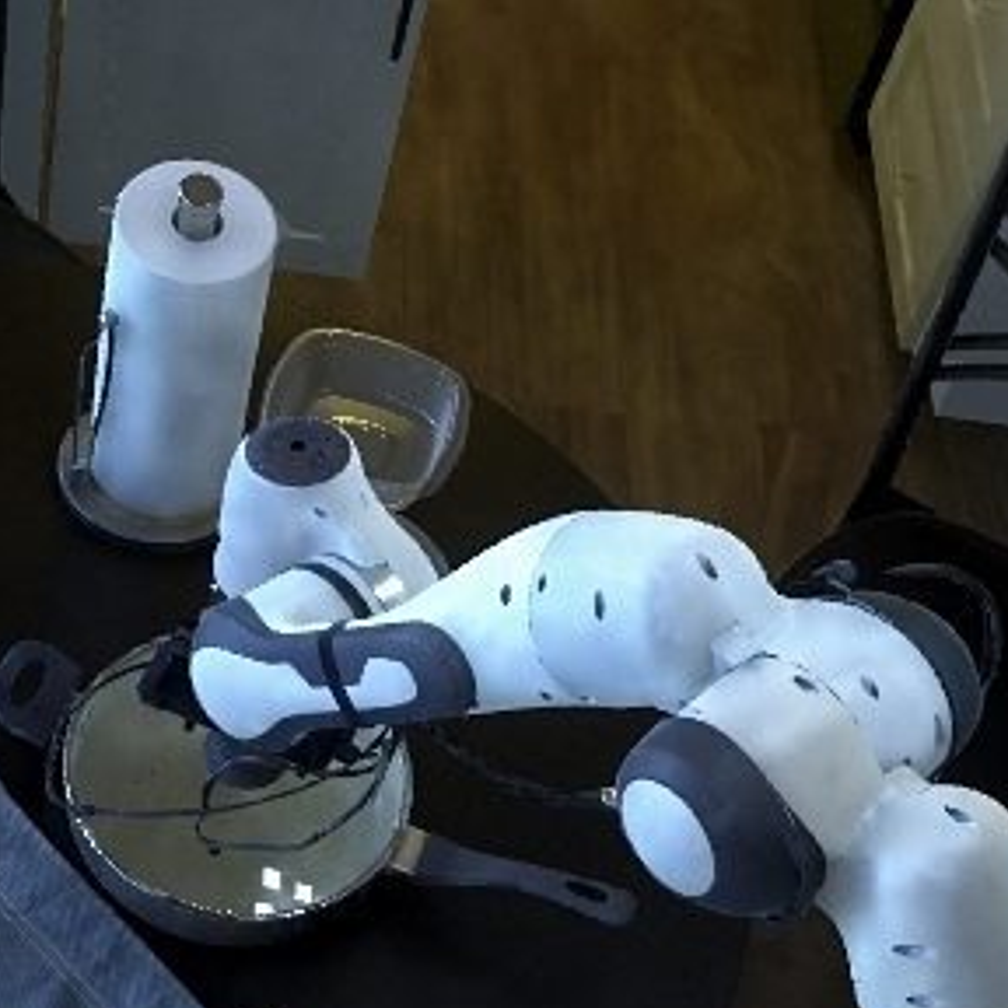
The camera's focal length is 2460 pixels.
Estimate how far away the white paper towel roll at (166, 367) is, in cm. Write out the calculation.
Actual span ≈ 30.3 cm
Edge pixels: (132, 506), (218, 164)
Span in pixels = √((218 − 132)² + (506 − 164)²) = 353 px
Depth = focal length × actual span / span in pixels = 2460 × 30.3 / 353 = 211.2 cm
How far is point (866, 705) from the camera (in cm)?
127.2
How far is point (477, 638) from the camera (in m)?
1.391
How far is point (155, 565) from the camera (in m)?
2.080
